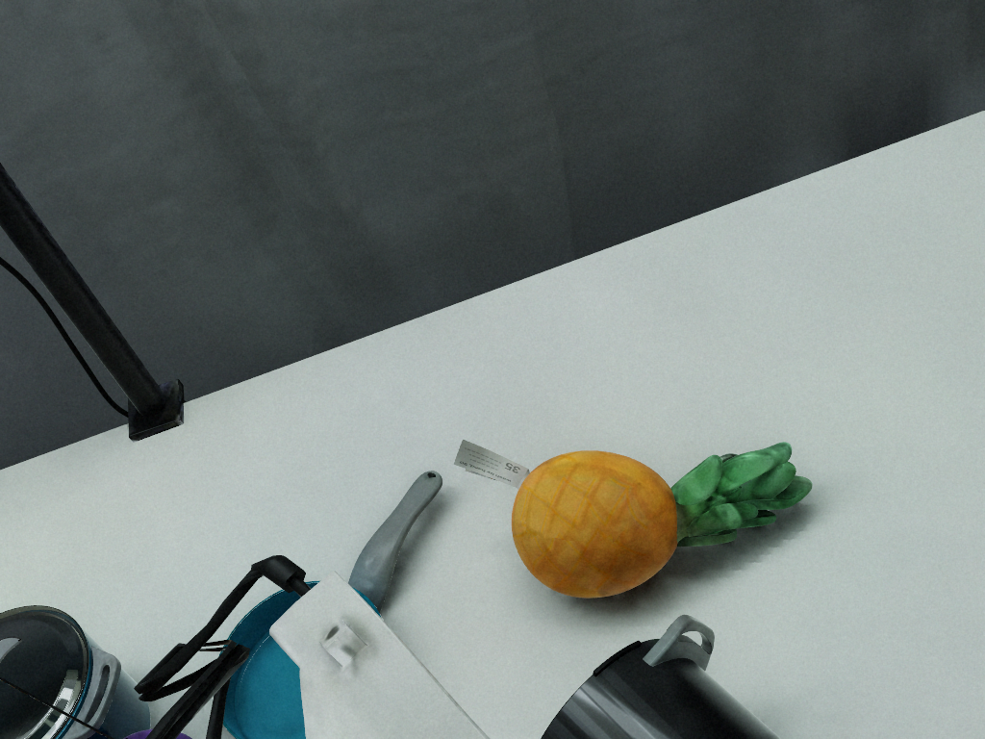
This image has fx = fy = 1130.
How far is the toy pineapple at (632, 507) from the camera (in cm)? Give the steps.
True span ≈ 7.6 cm
Edges: (632, 588), (633, 459)
Span in the image = √((633 − 632)² + (588 − 459)²) = 129 px
Distance from the camera = focal length × true span ÷ span in the image = 1130 × 7.6 ÷ 129 = 66.6 cm
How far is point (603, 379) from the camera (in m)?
0.805
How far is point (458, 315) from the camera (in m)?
0.891
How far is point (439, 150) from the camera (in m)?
1.391
